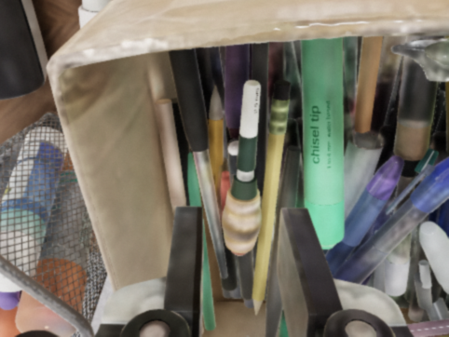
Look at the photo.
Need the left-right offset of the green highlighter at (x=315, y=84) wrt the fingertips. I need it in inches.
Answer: 1.4 inches right, roughly.
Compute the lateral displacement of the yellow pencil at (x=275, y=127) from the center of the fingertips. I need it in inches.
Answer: Probably 0.8 inches right.
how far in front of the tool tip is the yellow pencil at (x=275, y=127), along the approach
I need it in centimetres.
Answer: Looks like 8.0 centimetres.
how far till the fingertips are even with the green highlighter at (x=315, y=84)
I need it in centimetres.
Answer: 8.0 centimetres from the fingertips.
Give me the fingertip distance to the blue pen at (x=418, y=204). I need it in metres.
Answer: roughly 0.105 metres
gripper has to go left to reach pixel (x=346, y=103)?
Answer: No.
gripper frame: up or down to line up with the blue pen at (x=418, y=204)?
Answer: The gripper should go down.
